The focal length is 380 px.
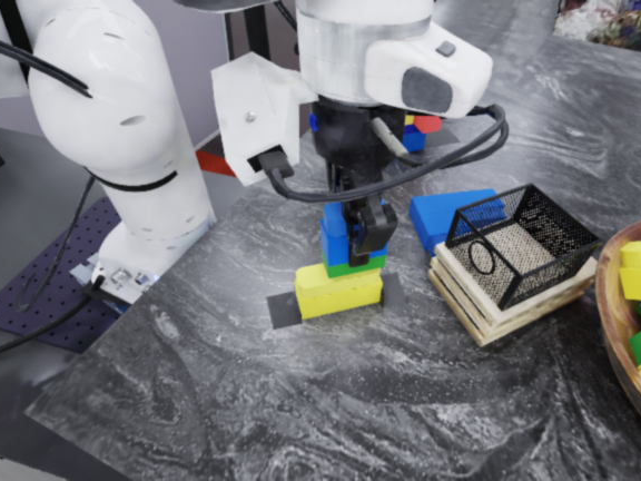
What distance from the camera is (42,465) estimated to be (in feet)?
1.72

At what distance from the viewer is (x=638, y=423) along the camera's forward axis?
13.62 inches

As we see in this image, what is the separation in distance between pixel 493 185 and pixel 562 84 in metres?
0.46

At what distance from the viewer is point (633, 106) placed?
75.8 cm

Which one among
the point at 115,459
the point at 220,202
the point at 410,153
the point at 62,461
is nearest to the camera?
the point at 115,459

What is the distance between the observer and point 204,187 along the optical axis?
51.6 cm

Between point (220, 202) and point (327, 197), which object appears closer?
point (327, 197)

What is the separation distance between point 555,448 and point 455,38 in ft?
1.21

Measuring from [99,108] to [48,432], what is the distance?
1.572 ft

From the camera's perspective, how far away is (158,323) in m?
0.45

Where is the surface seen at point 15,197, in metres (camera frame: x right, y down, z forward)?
(-0.639, -0.091, 0.869)

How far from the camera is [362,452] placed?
34.6 cm

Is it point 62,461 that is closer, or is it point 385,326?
point 385,326

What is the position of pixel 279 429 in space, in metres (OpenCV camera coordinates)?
(-0.037, 0.178, 0.363)

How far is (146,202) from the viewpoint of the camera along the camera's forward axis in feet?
1.49

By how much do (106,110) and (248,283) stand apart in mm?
241

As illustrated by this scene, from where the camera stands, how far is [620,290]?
16.11 inches
